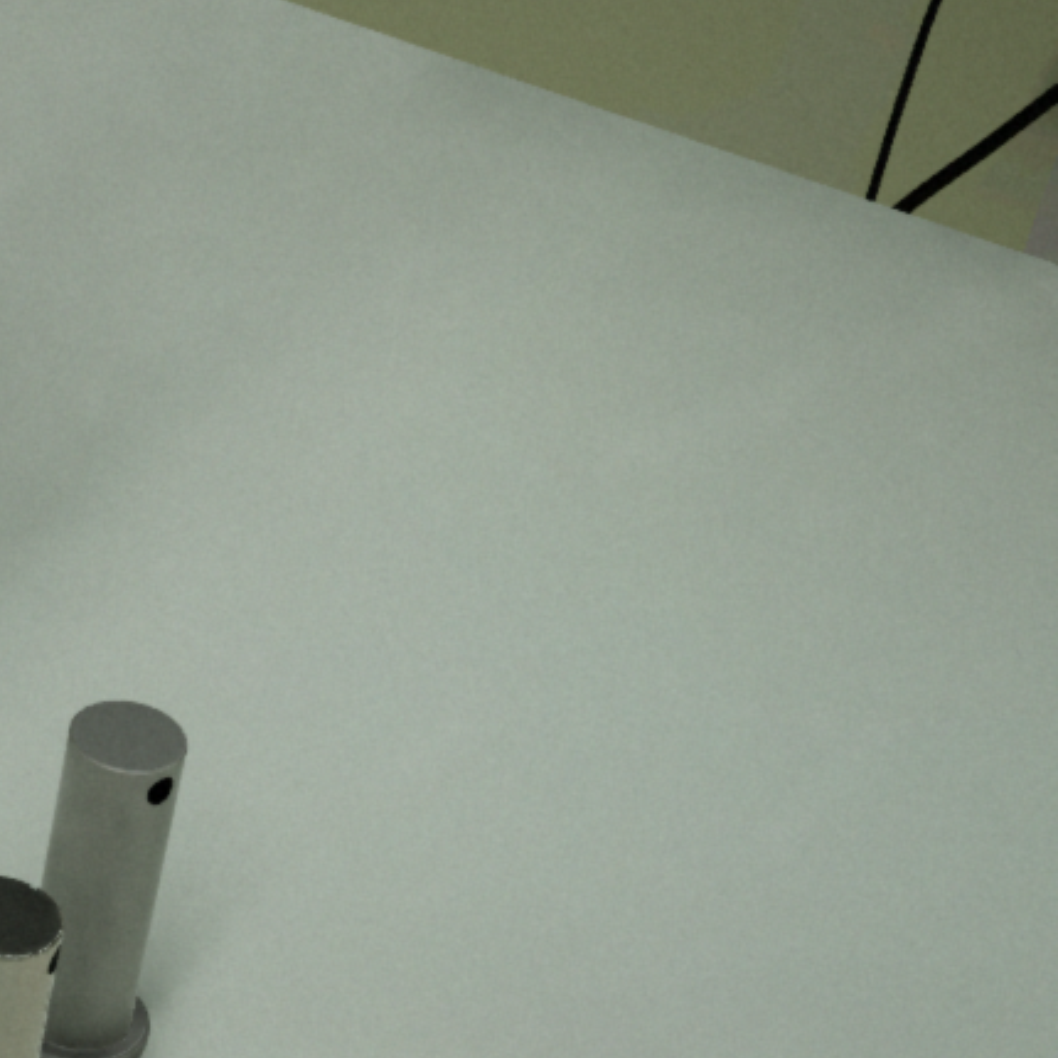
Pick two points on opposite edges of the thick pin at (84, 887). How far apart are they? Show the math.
Actual size ≈ 1.9 cm
Edges: (42, 882), (157, 897)
Apparent size = √((157 − 42)² + (897 − 882)²) = 116 px
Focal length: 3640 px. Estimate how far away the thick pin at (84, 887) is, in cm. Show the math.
Depth = focal length × actual size ÷ apparent size = 3640 × 1.9 ÷ 116 = 59.6 cm
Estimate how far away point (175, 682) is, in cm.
72.0
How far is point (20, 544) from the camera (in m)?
0.751
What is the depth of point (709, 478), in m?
0.814
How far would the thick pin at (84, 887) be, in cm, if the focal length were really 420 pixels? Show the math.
Depth = focal length × actual size ÷ apparent size = 420 × 1.9 ÷ 116 = 6.9 cm
